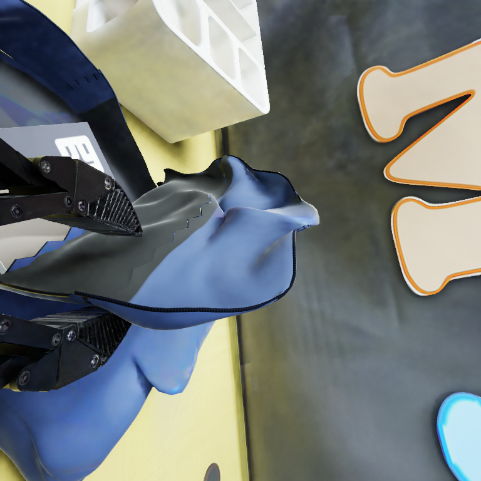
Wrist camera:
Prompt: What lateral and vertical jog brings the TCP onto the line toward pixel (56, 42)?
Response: 4.1 inches left, then 8.7 inches up

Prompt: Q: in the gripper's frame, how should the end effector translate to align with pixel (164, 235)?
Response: 0.8 inches right, then 1.0 inches up

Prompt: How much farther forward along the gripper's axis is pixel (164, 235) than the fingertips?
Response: 0.8 inches

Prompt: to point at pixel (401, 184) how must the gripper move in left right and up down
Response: 12.5 inches right, then 5.3 inches up

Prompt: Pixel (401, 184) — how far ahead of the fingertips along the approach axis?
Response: 10.4 inches

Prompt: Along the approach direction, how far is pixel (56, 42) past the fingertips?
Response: 2.0 inches

